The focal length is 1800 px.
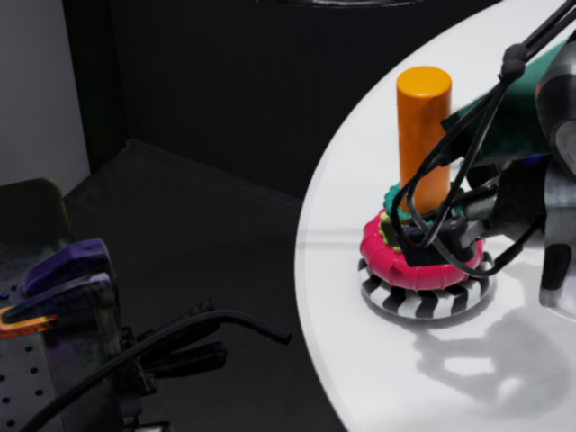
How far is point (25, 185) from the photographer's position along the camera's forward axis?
1.58 m

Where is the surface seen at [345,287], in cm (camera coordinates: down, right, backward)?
(5.6, 4.5, -141.6)

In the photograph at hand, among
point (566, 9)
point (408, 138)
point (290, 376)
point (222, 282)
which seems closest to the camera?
point (566, 9)

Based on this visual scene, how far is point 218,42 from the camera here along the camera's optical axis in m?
3.10

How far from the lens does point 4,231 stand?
153.0cm

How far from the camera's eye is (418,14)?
280.5cm

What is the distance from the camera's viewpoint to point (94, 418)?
134.8 centimetres

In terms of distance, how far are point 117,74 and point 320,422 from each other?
85.1 centimetres

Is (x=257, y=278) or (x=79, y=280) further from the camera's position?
(x=257, y=278)

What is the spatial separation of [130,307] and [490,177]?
5.715 feet

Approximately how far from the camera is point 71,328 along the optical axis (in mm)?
1428

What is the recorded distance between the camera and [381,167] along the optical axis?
1.53 m

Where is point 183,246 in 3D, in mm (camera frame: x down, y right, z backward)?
(53, -184, -3155)

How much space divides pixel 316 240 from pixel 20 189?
28.5cm

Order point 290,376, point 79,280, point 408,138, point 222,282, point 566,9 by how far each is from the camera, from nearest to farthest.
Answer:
1. point 566,9
2. point 408,138
3. point 79,280
4. point 290,376
5. point 222,282

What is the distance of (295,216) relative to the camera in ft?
10.49

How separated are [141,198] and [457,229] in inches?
81.58

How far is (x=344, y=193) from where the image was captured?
1508 millimetres

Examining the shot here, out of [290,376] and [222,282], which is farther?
[222,282]

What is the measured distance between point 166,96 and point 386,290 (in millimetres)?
1935

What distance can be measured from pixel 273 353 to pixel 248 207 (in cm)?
38.8

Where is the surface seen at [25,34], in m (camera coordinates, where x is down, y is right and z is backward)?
(-0.308, -0.445, -3.048)
